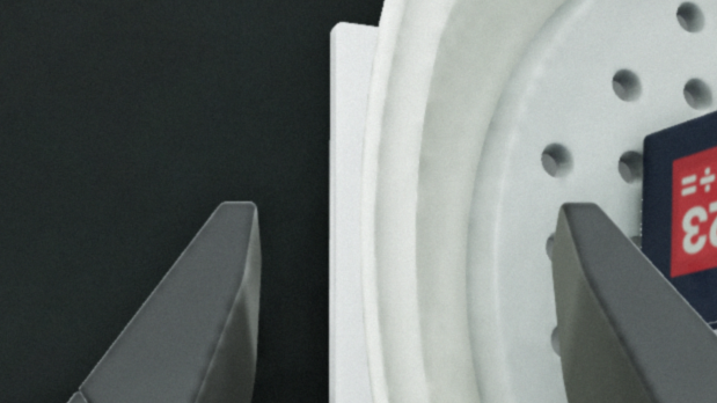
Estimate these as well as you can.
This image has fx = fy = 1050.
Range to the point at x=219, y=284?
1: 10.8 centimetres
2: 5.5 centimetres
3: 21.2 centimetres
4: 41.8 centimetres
1
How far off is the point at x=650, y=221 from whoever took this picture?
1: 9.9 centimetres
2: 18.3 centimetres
2
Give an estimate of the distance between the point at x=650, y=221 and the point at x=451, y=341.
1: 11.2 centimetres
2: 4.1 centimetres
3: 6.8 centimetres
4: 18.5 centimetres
2
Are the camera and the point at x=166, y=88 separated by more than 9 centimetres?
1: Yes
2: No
1
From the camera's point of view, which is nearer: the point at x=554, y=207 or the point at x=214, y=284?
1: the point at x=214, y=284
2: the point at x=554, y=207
1
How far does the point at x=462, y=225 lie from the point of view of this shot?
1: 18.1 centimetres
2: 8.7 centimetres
1
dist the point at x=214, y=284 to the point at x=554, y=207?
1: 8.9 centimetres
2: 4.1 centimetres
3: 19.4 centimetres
1
